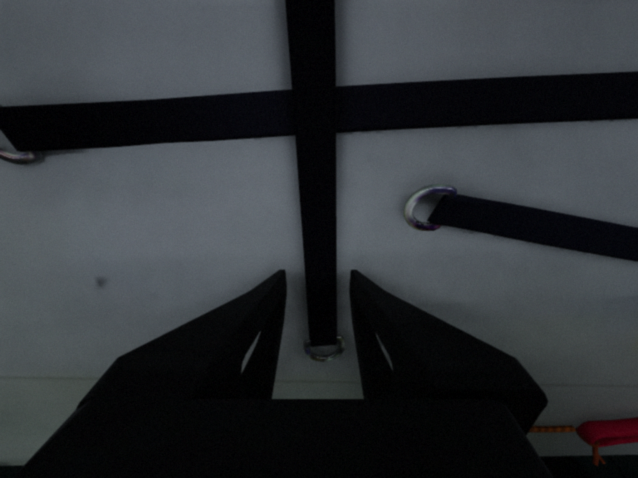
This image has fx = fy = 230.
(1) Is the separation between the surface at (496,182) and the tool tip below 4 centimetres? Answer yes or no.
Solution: no
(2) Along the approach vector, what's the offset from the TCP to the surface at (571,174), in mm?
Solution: 11
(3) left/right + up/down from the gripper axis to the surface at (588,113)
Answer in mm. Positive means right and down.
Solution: 110, -75
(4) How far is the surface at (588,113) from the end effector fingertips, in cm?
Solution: 13.4
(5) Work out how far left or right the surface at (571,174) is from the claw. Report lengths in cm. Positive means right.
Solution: 11.5
